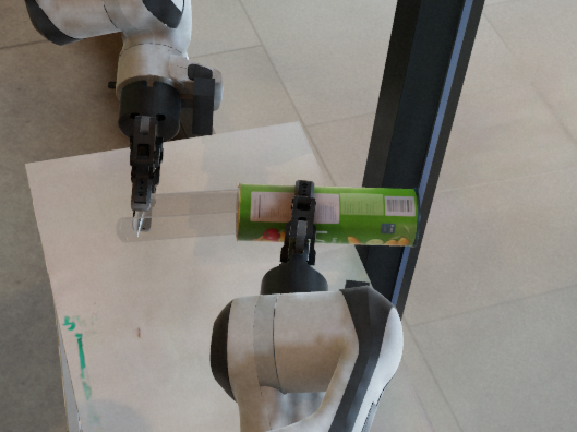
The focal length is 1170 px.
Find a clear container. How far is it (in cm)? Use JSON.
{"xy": [166, 207], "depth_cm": 134.3}
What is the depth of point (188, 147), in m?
1.660
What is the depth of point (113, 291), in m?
1.484
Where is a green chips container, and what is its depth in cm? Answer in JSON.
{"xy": [385, 213], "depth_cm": 133.7}
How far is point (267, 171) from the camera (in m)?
1.636
